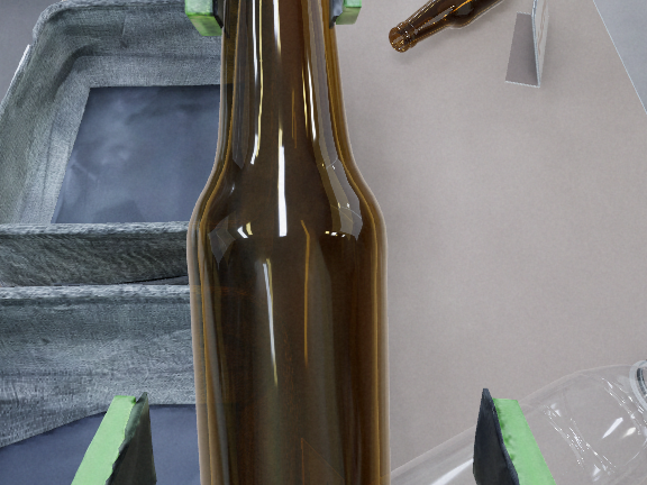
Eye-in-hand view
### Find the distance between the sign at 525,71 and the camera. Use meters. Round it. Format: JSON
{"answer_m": 0.66}

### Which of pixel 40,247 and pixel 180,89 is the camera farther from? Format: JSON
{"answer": "pixel 180,89"}

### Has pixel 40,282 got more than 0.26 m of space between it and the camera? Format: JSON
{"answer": true}

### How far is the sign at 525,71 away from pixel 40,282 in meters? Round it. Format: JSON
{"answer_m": 0.49}

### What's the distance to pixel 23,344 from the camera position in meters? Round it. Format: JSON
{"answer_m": 0.42}

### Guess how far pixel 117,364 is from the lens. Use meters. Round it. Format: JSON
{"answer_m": 0.45}

